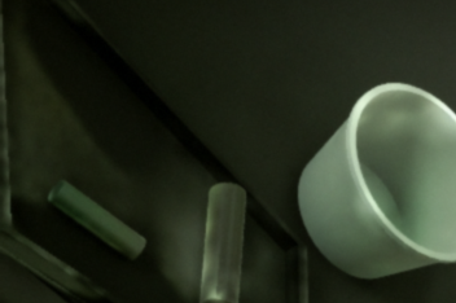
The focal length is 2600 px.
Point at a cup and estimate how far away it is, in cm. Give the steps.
Pixel: (390, 150)
Edge pixels: (375, 88), (410, 269)
Span in the image = √((410 − 375)² + (269 − 88)²) = 184 px
Physical span ≈ 6.1 cm
Depth = focal length × physical span / span in the image = 2600 × 6.1 / 184 = 86.2 cm
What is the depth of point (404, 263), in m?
0.858
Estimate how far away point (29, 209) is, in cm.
78.9
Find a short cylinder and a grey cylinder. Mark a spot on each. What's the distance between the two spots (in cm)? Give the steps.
Short cylinder: pixel (115, 232), depth ≈ 79.8 cm
Grey cylinder: pixel (229, 198), depth ≈ 83.1 cm
Difference across the image ≈ 3.5 cm
Depth difference = 83.1 − 79.8 = 3.3 cm
Total distance = √(difference across the image² + depth difference²) = √(3.5² + 3.3²) = 4.8 cm
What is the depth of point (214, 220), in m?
0.827
